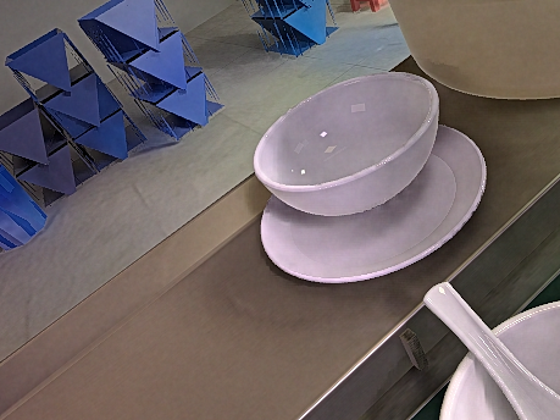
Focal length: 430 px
Input: Guess how far the white bowl @ (372, 160) is from the lens. (Unit: cm)
Output: 29.3
Input: For a 6 cm opening, is the white bowl @ (372, 160) narrow enough? Yes or no?
Output: No.
